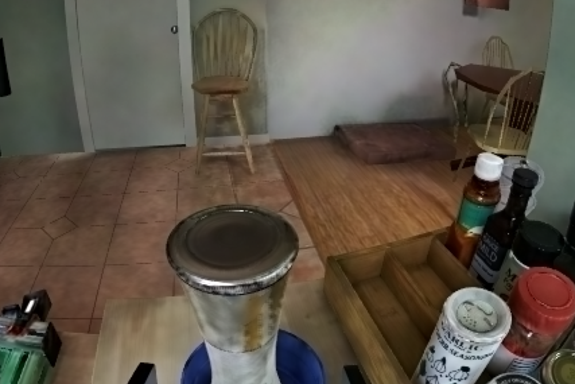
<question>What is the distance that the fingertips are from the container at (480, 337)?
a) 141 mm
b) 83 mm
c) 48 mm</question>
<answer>a</answer>
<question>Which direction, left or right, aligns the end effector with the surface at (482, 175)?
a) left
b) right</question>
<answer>b</answer>
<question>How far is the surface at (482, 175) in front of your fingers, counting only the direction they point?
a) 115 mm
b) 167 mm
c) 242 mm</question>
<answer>b</answer>
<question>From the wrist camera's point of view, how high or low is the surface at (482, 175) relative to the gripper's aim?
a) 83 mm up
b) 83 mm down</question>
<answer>a</answer>
